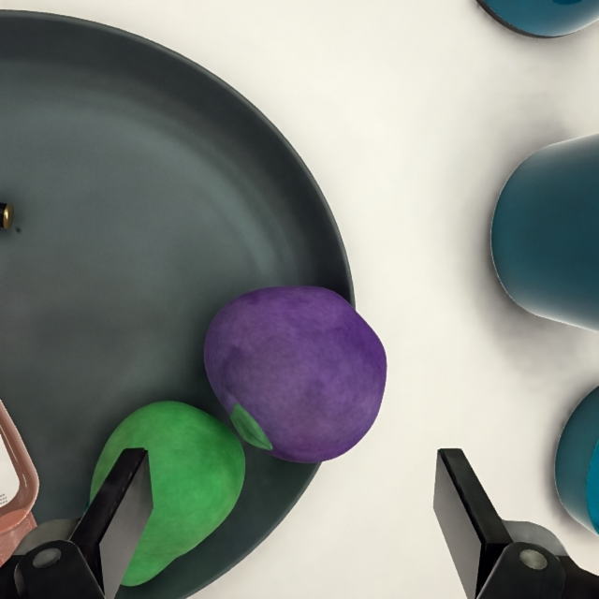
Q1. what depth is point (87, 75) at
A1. 21.1 centimeters

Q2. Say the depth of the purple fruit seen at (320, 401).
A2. 18.3 centimeters

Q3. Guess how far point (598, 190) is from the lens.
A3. 22.7 centimeters

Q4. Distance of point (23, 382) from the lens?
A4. 22.5 centimeters

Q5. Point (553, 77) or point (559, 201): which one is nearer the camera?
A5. Point (559, 201)

